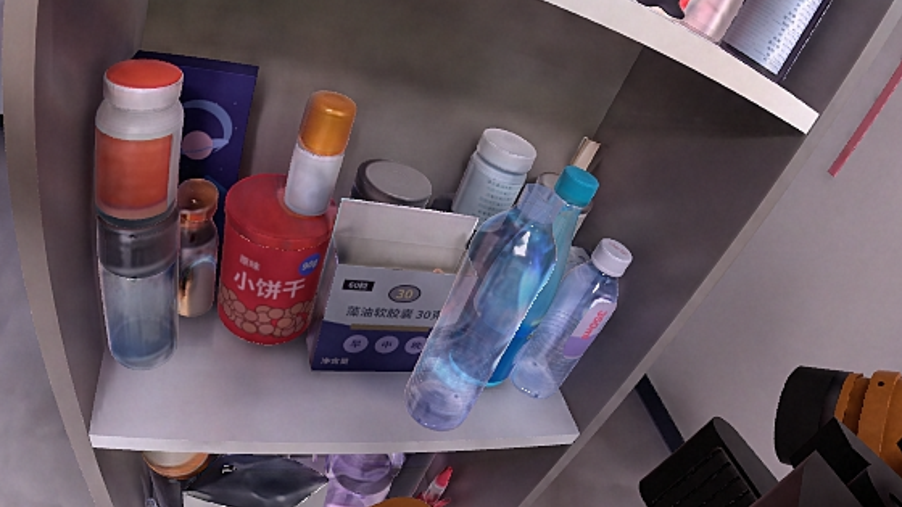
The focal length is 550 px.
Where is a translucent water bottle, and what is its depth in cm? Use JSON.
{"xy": [525, 242], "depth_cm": 35.1}
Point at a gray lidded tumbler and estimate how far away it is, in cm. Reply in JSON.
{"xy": [139, 330], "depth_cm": 34.2}
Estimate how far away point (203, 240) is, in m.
0.388
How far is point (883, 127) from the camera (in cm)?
127.4
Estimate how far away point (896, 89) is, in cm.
122.6
